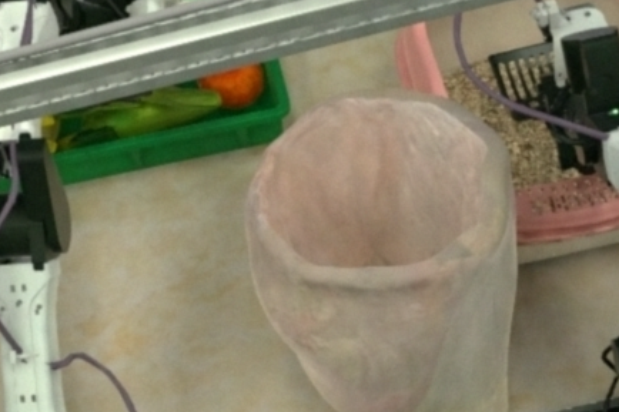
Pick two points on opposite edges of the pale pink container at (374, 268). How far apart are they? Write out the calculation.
Physical size: about 26.1 cm
Opposite edges: (251, 268), (517, 268)
Size in the image = 517 - 251 = 266 px
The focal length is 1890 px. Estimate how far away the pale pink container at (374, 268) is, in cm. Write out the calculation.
Distance = focal length * physical size / size in the image = 1890 * 26.1 / 266 = 185.4 cm
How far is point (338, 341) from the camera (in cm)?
171.2
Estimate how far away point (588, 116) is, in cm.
175.1
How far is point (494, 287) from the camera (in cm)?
179.7
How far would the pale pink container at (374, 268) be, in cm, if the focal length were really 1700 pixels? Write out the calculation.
Distance = focal length * physical size / size in the image = 1700 * 26.1 / 266 = 166.8 cm
